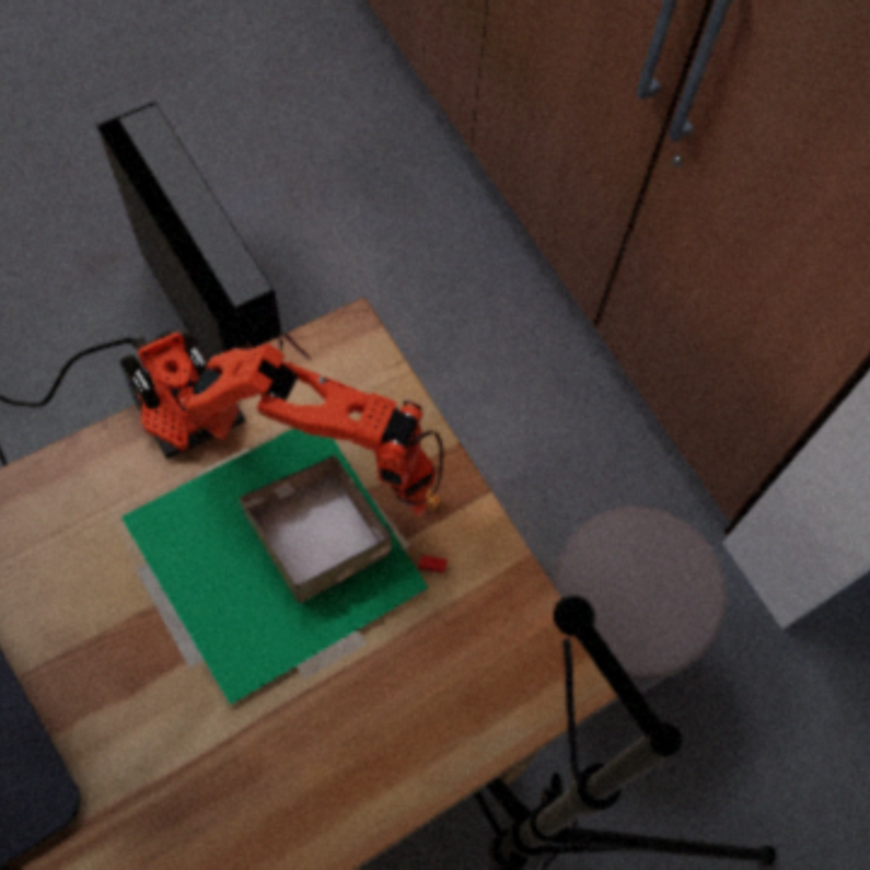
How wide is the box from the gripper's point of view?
0.4 feet
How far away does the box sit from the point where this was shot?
About 4.8 feet.
